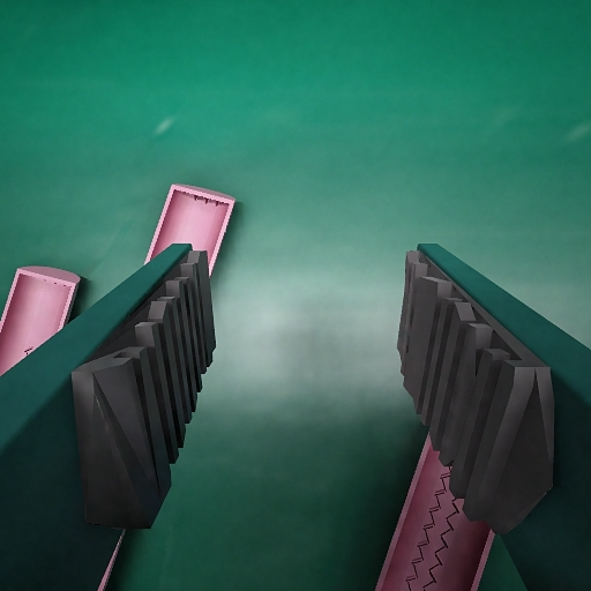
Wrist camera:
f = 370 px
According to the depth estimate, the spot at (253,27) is seventeen centimetres from the camera.
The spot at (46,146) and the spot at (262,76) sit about eleven centimetres from each other.
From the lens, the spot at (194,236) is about sixteen centimetres away.
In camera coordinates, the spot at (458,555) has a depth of thirteen centimetres.
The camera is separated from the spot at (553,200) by fourteen centimetres.
